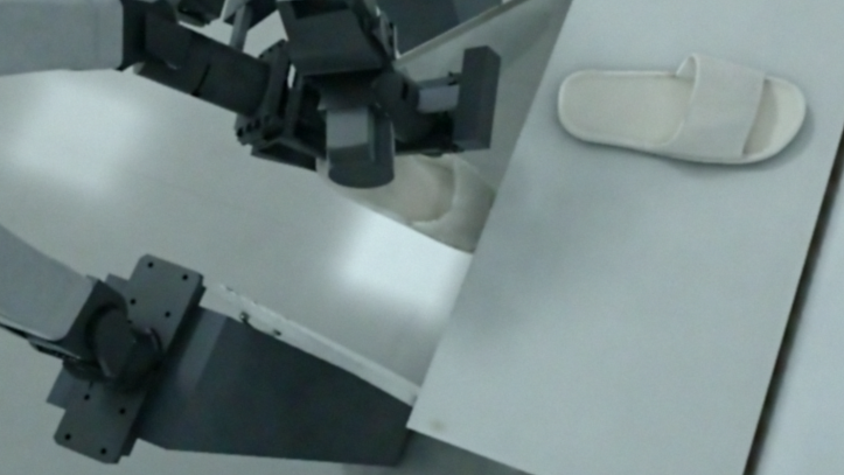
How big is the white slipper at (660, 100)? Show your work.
True span ~ 24.9 cm
Endpoints: (562, 81), (799, 127)
Span in the image = sqrt((799 - 562)**2 + (127 - 81)**2) = 241 px
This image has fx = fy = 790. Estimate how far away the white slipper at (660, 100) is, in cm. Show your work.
Distance = focal length * true span / span in the image = 790 * 24.9 / 241 = 81.6 cm
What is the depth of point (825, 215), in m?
0.84
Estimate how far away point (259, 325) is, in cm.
174.8
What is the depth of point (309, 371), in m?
1.04
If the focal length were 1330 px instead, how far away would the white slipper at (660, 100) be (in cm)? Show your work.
Distance = focal length * true span / span in the image = 1330 * 24.9 / 241 = 137.4 cm
